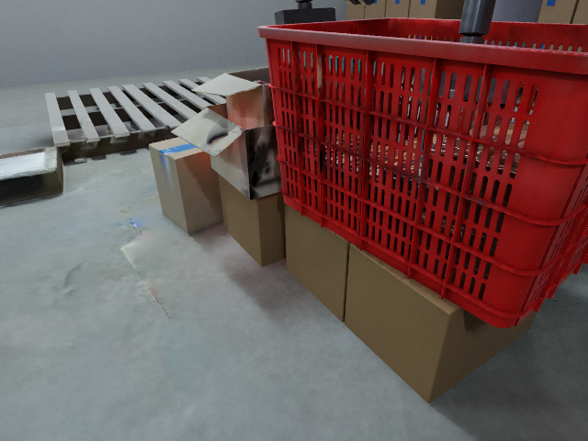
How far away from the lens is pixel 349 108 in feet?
2.16

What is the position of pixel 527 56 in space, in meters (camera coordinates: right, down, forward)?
(0.244, -0.171, 0.408)

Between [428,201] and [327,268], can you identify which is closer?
[428,201]

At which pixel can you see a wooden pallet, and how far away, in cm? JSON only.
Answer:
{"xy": [150, 110], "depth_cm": 222.0}

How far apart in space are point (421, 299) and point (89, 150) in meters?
1.75

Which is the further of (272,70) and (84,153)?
(84,153)

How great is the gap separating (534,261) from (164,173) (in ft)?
3.35

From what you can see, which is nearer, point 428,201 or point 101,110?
point 428,201

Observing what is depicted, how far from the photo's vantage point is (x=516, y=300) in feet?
1.81

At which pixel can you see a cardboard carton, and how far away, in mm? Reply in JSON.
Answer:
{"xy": [255, 179], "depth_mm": 943}

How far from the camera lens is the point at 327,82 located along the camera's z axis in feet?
2.22

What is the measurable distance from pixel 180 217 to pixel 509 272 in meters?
0.97

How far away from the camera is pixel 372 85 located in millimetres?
603

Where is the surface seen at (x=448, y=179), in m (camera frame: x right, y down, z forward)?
(0.220, -0.058, 0.556)

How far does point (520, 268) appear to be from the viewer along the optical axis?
0.52 meters

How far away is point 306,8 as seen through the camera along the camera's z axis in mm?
1010

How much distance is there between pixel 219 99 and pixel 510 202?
7.210 ft

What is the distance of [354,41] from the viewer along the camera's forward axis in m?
0.58

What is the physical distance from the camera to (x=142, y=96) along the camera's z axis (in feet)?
8.30

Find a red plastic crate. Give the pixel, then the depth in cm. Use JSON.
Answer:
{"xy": [557, 223], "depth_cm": 47.1}
